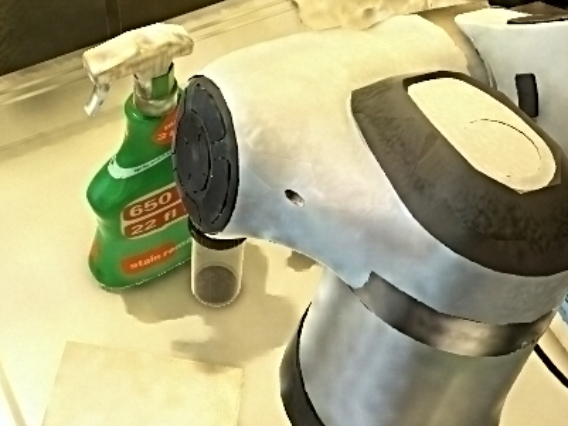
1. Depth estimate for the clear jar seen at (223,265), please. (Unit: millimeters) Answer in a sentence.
The range from the camera to the clear jar seen at (223,265) is 864 mm.
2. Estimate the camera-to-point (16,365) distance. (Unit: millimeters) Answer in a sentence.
Point (16,365) appears at a camera distance of 874 mm.
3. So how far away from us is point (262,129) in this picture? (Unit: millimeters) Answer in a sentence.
From the viewpoint of this photo, point (262,129) is 446 mm away.
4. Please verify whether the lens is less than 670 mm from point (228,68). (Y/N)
Y.
